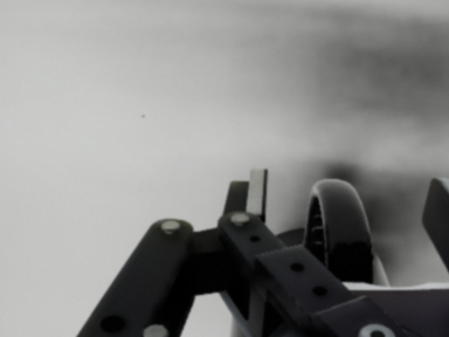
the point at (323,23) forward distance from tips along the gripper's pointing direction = 0.034 metres
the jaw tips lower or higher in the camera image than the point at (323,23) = lower
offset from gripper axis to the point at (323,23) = 0.008 metres to the left / 0.060 metres up
